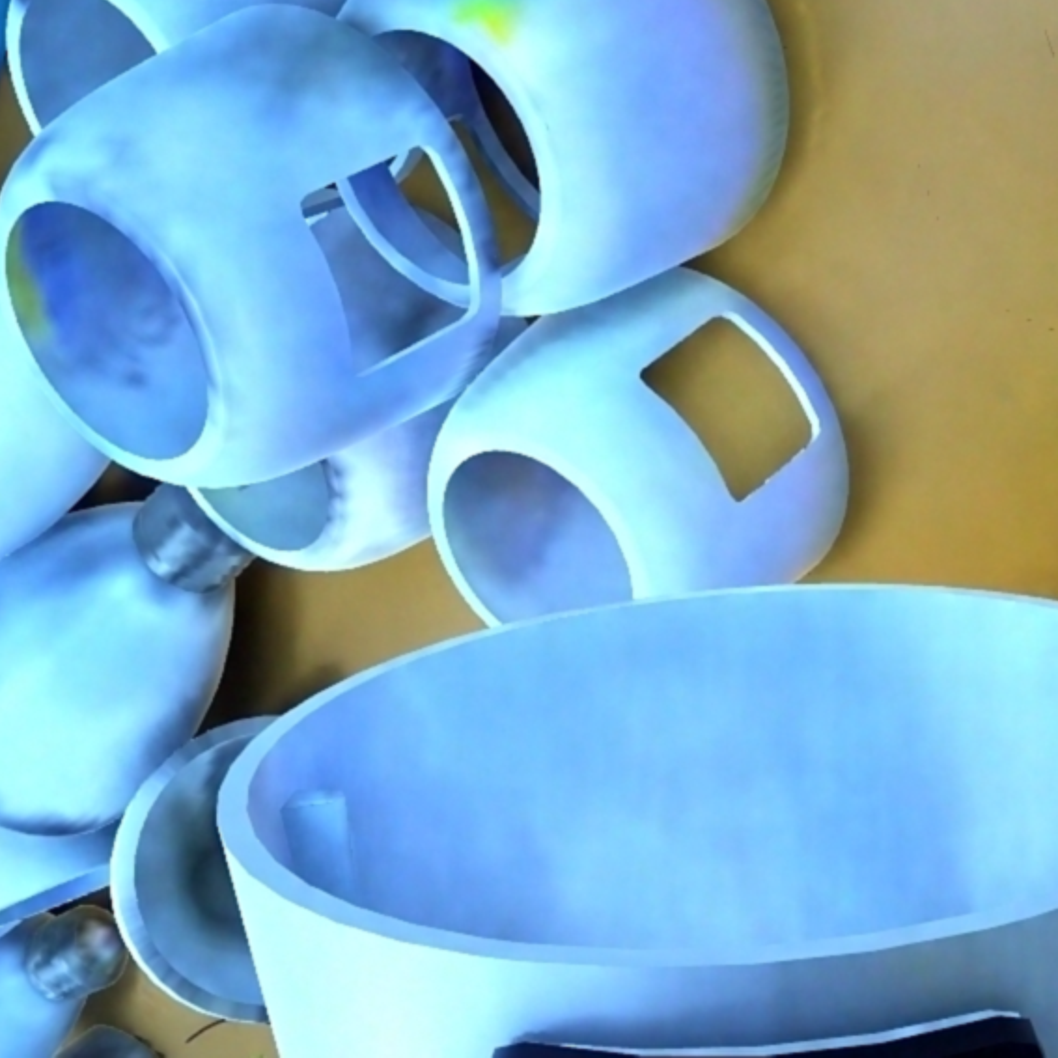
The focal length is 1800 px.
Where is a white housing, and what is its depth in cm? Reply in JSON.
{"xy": [215, 254], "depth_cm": 23.7}
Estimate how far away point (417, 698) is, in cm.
13.7
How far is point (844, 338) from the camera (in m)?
0.301
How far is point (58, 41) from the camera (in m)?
0.323
